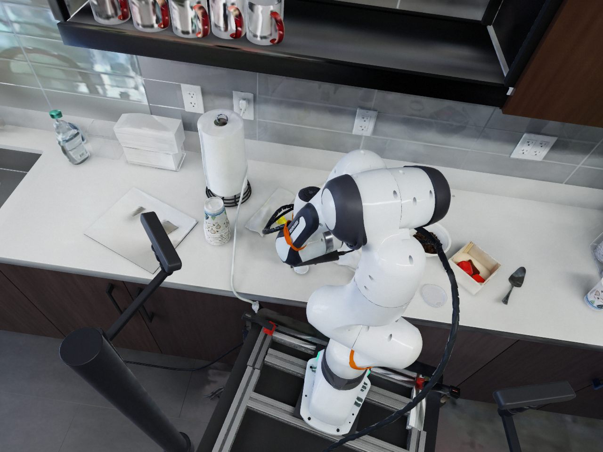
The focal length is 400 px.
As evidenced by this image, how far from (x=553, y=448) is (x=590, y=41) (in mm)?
1868

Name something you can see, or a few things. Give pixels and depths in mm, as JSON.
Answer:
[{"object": "metal spatula", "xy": [521, 271], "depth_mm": 1411}, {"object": "mug", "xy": [264, 14], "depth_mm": 892}]

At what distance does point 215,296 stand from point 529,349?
3.582 feet

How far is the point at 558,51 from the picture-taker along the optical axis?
0.822m

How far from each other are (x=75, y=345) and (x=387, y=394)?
3.159 feet

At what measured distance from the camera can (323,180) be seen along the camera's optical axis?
5.277ft

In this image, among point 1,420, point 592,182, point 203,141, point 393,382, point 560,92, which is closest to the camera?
point 560,92

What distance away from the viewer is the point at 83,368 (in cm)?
34.1

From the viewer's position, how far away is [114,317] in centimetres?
160.2

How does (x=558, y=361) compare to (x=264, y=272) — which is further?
(x=558, y=361)

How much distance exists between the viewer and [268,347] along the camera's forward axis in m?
1.187

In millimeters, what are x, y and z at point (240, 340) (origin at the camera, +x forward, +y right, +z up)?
(1631, -251, -466)

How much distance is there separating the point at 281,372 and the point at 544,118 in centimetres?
96.1

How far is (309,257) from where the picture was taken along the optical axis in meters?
1.006

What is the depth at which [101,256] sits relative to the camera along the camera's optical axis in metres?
1.314

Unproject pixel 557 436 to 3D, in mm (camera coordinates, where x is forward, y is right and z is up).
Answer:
(1901, 1218, -1001)

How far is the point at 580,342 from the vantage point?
126.6cm

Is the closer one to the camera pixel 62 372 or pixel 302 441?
pixel 302 441
